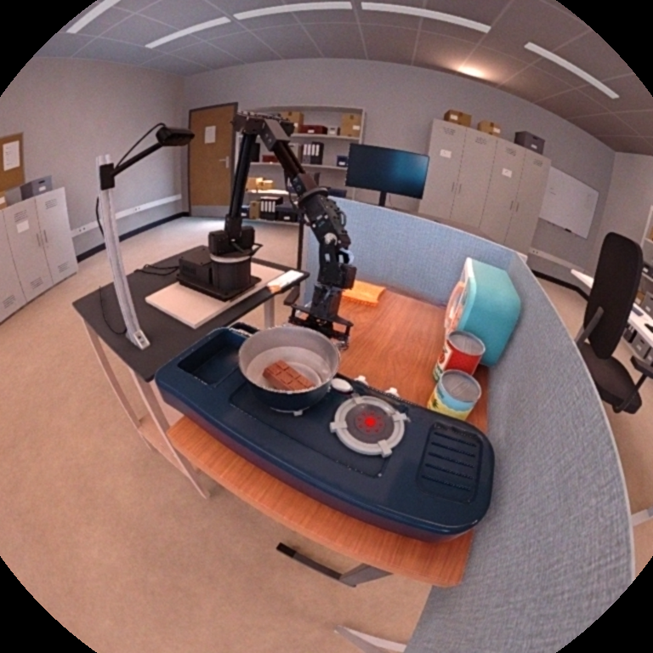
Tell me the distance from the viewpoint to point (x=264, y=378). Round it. 34cm.
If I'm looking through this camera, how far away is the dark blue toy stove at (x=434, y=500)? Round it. 22cm.
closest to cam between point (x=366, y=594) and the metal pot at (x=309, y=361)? The metal pot at (x=309, y=361).
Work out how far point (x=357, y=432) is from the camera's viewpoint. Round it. 29cm.
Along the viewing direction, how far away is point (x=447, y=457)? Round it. 27cm.
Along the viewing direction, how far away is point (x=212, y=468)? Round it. 27cm.
